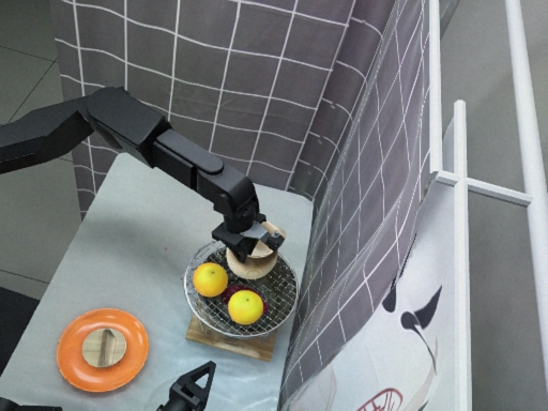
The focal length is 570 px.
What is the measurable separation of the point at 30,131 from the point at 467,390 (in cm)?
100.4

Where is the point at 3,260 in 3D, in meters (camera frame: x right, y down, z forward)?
(-1.046, 0.213, 2.200)

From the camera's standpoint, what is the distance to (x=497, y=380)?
3.786ft

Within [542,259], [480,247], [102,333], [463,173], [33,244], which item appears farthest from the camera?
[33,244]

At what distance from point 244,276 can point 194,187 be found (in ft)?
0.769

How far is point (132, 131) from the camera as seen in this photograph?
1098mm

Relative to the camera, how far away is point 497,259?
4.304ft

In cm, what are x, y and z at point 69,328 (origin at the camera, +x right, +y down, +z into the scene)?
(-47.0, 28.1, 130.2)

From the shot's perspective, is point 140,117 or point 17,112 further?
point 17,112

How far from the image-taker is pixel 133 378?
1.258m

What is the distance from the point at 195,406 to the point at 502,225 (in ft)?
2.648

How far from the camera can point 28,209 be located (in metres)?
2.361

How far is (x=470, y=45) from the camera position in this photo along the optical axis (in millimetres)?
2022

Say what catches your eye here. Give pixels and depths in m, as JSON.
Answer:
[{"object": "yellow-orange citrus fruit", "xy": [242, 300], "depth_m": 1.194}, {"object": "orange coloured plate", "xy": [137, 355], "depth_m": 1.302}]

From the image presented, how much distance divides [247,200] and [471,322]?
65.5cm

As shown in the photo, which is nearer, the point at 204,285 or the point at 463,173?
the point at 463,173

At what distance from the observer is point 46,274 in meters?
2.197

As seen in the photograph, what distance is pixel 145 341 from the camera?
4.322 ft
